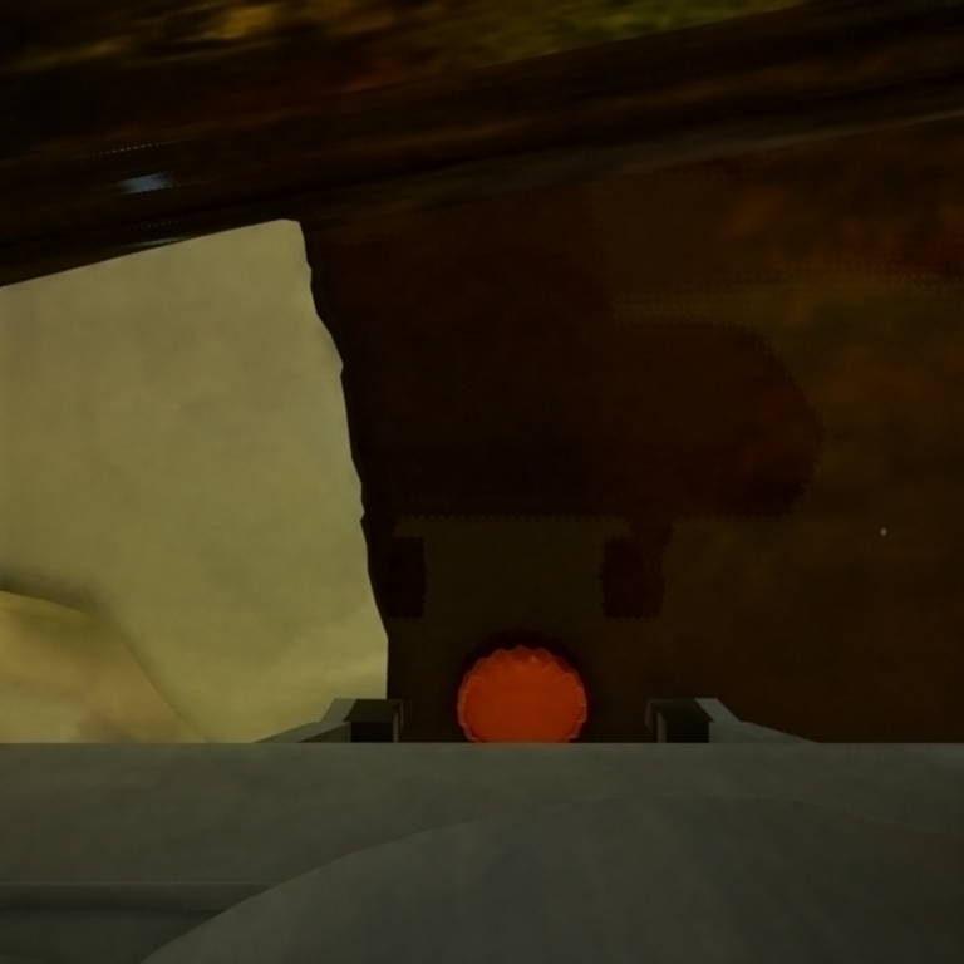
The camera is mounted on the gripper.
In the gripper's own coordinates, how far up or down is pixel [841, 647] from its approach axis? 1.4 cm up
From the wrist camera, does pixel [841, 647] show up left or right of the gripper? right
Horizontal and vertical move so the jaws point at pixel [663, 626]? 3.5 cm to the right / 1.9 cm up
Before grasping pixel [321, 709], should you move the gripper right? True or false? false
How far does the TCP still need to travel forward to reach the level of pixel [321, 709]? 2.5 cm
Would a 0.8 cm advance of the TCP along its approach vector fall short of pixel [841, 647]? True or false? true
